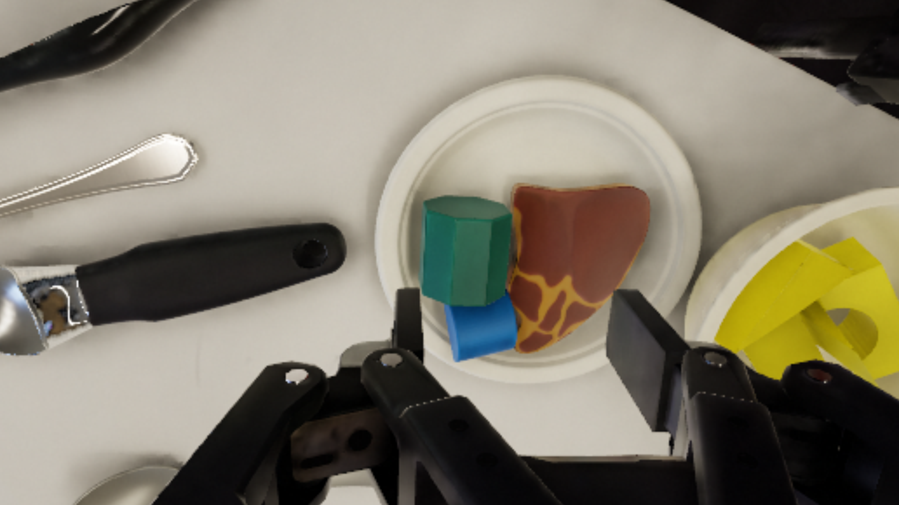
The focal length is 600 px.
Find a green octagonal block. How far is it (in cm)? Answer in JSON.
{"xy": [462, 227], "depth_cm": 24.5}
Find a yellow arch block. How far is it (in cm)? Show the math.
Position in the image: (887, 345)
Endpoints: (832, 244), (891, 374)
Span in pixels = √((891 − 832)² + (374 − 244)²) = 143 px
Physical span ≈ 6.7 cm
Depth = focal length × physical span ÷ span in pixels = 600 × 6.7 ÷ 143 = 28.1 cm
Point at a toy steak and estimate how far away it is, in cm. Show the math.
Position in the image: (561, 277)
Endpoints: (577, 188), (577, 326)
Span in pixels = 326 − 188 = 138 px
Physical span ≈ 6.8 cm
Depth = focal length × physical span ÷ span in pixels = 600 × 6.8 ÷ 138 = 29.6 cm
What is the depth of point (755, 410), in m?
0.100
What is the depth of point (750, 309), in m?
0.278
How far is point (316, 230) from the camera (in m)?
0.268
